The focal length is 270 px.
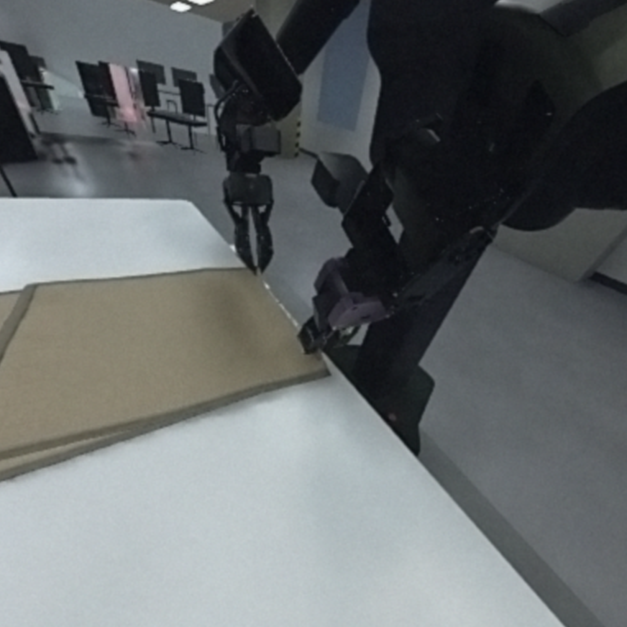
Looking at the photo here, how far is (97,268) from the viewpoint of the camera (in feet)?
1.733

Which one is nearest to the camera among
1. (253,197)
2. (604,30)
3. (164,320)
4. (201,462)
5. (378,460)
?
(604,30)

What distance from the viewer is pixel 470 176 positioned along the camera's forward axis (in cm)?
17.6

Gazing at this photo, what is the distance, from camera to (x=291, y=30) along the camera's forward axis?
0.646m

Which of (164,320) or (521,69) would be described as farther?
(164,320)

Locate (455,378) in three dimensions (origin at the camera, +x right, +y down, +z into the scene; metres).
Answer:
(0.855, 0.423, 1.557)

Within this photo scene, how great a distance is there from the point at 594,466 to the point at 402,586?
66.96 inches

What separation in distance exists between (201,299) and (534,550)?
139.3 cm

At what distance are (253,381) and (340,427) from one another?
12.4cm

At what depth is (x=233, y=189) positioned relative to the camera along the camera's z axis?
509 millimetres

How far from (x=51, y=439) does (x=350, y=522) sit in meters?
0.301

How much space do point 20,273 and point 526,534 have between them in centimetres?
164.1

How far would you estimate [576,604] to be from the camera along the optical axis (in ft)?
2.434

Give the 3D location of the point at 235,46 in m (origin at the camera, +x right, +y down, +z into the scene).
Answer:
(-0.114, -0.385, 0.470)

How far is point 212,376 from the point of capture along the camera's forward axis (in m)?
0.341

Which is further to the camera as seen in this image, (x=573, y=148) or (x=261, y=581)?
(x=261, y=581)

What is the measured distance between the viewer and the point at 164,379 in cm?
33.1

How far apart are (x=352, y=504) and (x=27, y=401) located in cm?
35.8

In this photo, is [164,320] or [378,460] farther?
[164,320]

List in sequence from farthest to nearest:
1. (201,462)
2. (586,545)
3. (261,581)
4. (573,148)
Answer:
(586,545) > (201,462) > (261,581) > (573,148)

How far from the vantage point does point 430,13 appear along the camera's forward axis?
1.320 ft

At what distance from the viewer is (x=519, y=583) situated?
206 mm

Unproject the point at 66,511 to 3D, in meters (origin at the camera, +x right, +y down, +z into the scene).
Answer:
(-0.207, 0.171, 0.210)
